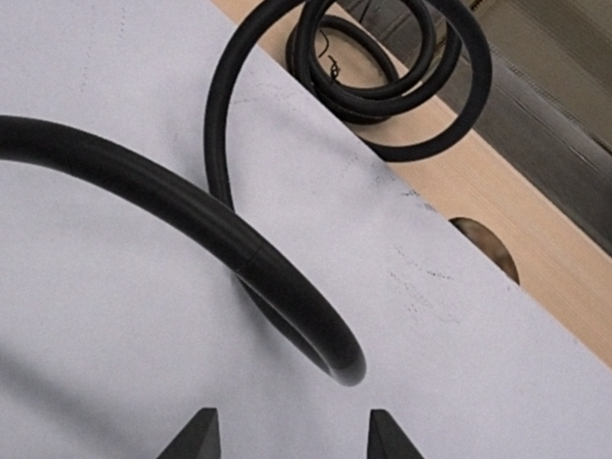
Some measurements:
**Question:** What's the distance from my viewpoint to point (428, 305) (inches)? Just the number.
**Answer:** 8.5

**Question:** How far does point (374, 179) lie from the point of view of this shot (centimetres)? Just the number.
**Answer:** 23.6

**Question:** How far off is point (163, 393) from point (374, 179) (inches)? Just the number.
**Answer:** 5.0

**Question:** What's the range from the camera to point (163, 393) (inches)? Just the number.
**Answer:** 6.0

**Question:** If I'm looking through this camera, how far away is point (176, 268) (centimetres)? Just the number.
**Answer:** 17.3

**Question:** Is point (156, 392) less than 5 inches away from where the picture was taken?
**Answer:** No.

